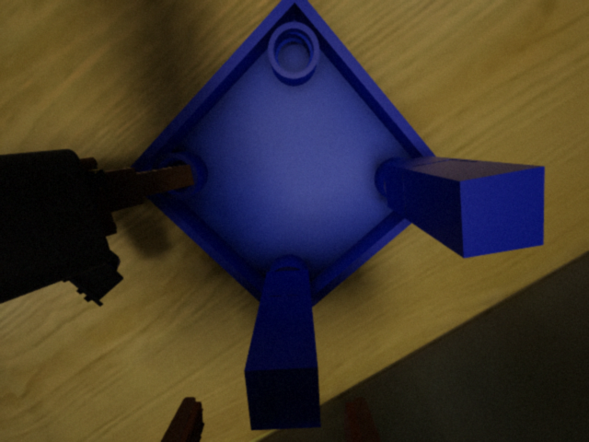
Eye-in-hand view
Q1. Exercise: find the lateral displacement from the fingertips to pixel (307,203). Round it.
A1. Right by 2 cm.

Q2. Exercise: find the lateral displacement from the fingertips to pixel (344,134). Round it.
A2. Right by 4 cm.

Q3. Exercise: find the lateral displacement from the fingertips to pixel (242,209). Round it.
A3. Left by 3 cm.

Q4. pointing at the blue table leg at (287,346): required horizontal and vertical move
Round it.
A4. Right by 0 cm, up by 1 cm.

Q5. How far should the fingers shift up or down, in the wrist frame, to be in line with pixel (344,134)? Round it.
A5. Up by 10 cm.

